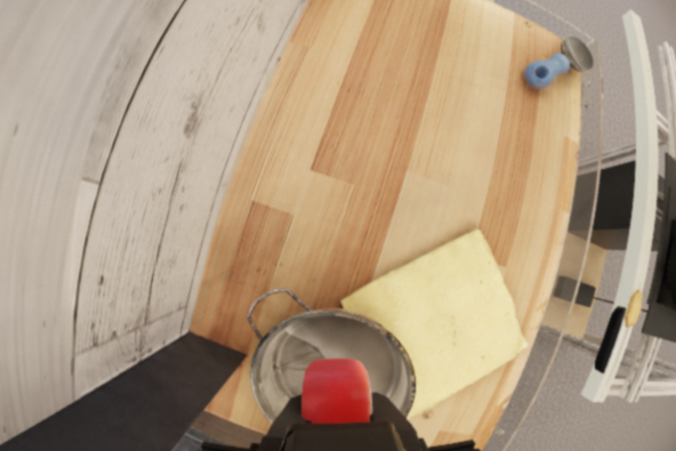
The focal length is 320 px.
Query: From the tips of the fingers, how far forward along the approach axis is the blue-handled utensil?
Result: About 0.064 meters
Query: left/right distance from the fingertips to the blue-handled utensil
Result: Right: 0.218 meters
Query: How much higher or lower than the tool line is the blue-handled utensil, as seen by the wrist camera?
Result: Up: 0.244 meters
